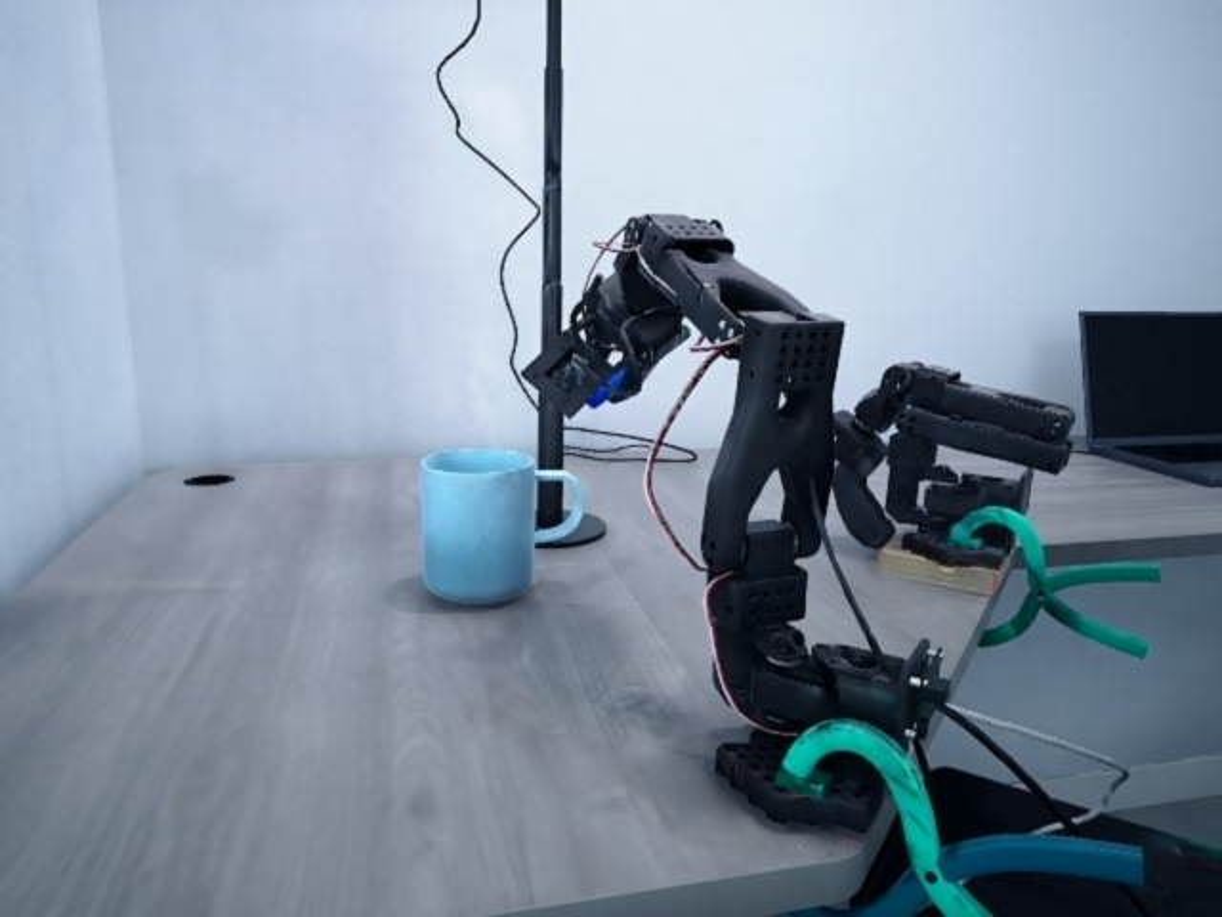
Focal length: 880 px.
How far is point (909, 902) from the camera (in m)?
0.420
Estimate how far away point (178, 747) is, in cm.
50.3
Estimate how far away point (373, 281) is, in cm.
118.2
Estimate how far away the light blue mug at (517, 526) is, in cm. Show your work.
Actual size: about 12.8 cm
Opposite edges: (422, 526), (576, 526)
Size in the image = 576 - 422 = 154 px
Distance from the camera = focal length * actual size / size in the image = 880 * 12.8 / 154 = 73.1 cm
